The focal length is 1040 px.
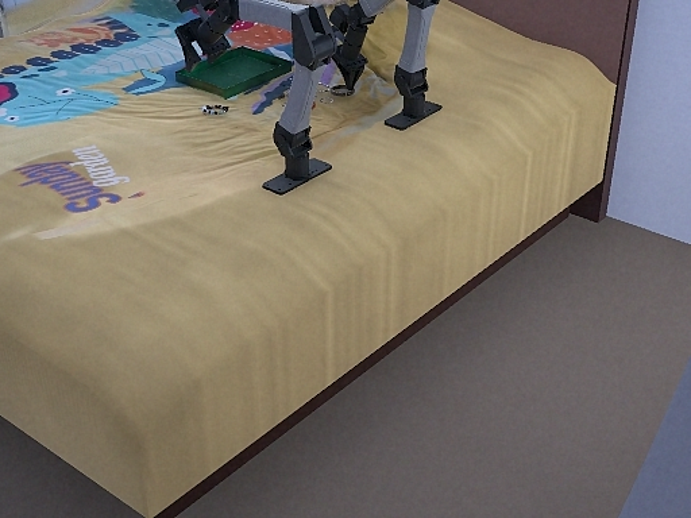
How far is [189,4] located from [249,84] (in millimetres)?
560

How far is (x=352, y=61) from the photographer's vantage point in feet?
10.083

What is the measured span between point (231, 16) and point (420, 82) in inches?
24.96

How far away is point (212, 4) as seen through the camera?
8.430 feet

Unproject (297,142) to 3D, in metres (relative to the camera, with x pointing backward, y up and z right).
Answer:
(-2.595, 0.292, -0.120)

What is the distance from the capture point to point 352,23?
296.4cm

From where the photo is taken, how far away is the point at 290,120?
2552 millimetres

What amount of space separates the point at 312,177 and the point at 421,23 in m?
0.541

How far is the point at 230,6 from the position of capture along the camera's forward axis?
2.506m

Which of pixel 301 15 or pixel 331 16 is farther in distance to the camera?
pixel 331 16

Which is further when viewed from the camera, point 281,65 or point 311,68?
point 281,65

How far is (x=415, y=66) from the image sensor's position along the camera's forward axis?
2.886 metres

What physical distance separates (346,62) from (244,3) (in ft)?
2.068

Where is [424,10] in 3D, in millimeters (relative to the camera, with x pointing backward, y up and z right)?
(-2782, 668, 212)

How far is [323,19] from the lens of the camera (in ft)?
7.945

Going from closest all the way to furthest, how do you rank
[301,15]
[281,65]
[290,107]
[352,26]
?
[301,15] < [290,107] < [352,26] < [281,65]

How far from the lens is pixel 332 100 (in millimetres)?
3084
